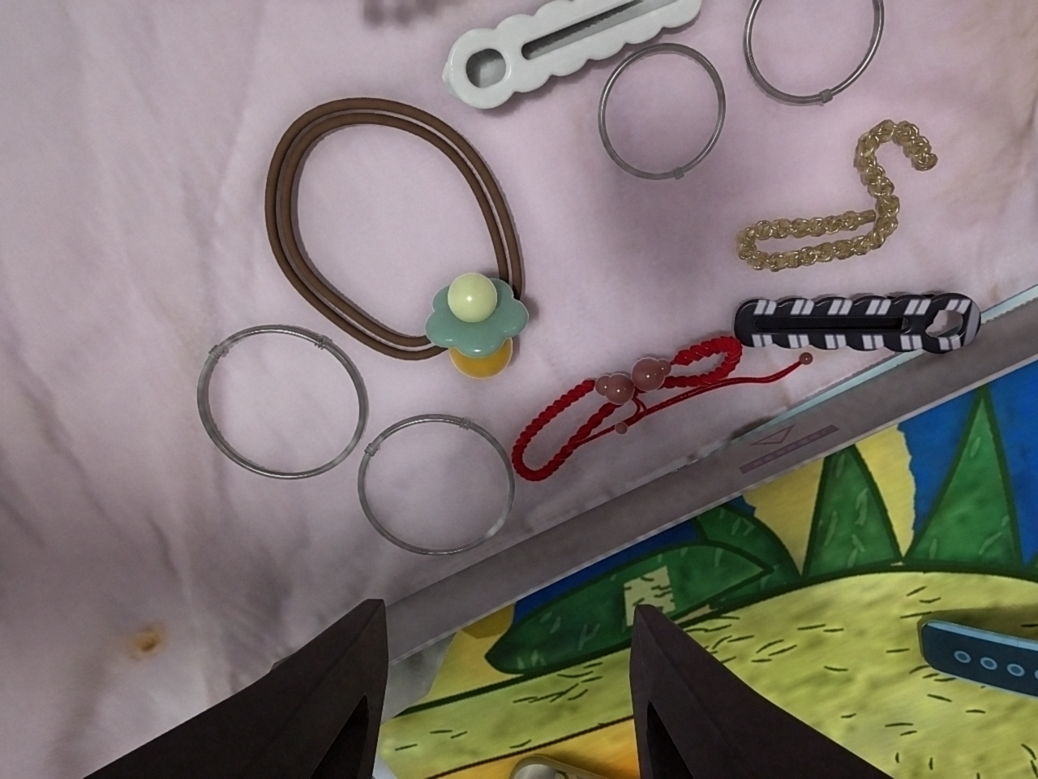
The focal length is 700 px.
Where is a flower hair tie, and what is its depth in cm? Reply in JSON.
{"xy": [482, 349], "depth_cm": 16.2}
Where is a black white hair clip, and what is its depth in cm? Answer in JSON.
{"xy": [789, 320], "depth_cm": 18.6}
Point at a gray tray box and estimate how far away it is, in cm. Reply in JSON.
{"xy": [546, 553], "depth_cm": 18.9}
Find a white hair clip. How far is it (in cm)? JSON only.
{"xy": [518, 66], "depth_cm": 15.3}
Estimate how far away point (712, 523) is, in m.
0.199
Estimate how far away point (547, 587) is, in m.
0.204
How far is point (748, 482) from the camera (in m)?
0.165
